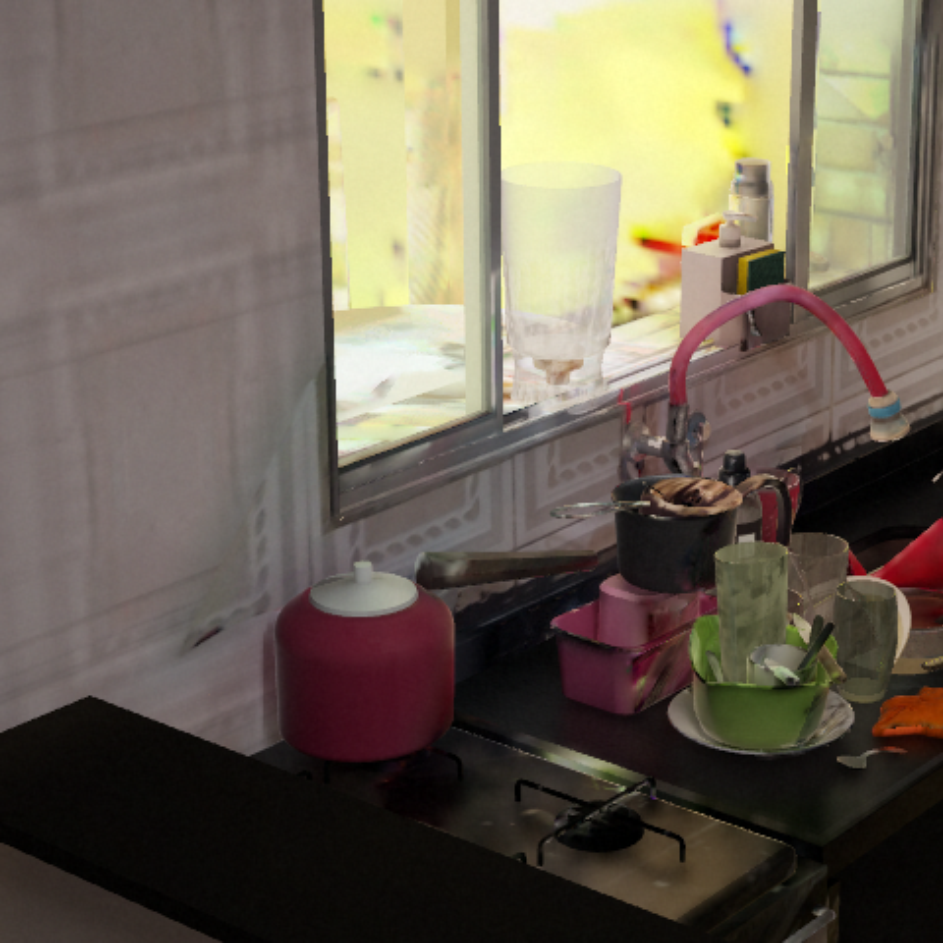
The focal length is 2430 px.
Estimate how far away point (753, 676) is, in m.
2.52
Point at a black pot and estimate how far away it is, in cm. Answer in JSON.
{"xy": [678, 560], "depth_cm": 262.2}
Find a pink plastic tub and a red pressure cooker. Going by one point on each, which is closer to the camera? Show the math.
Pink plastic tub: at (596, 666), depth ≈ 262.3 cm
Red pressure cooker: at (332, 670), depth ≈ 236.5 cm
Depths: 236.5 < 262.3
Closer: red pressure cooker
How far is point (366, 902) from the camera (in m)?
1.94
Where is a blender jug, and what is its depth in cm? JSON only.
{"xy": [566, 336], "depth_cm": 282.4}
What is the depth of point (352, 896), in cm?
194.4
